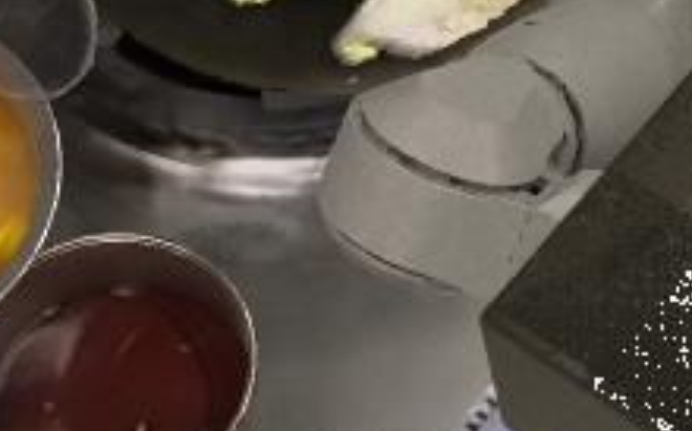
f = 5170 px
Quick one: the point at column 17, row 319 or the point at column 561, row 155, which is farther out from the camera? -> Comparing the point at column 561, row 155 with the point at column 17, row 319, the object at greater depth is the point at column 17, row 319.
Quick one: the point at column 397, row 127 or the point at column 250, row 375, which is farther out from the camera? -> Comparing the point at column 250, row 375 with the point at column 397, row 127, the object at greater depth is the point at column 250, row 375.
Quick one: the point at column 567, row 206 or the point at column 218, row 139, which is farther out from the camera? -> Comparing the point at column 218, row 139 with the point at column 567, row 206, the object at greater depth is the point at column 218, row 139.
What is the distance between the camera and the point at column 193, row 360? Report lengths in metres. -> Judging by eye, the point at column 193, row 360 is 3.45m from the camera.
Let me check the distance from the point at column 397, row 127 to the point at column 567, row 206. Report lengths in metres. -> Going straight from the point at column 397, row 127 to the point at column 567, row 206 covers 0.10m.
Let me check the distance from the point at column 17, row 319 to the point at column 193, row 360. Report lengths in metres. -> The Euclidean distance from the point at column 17, row 319 to the point at column 193, row 360 measures 0.12m.
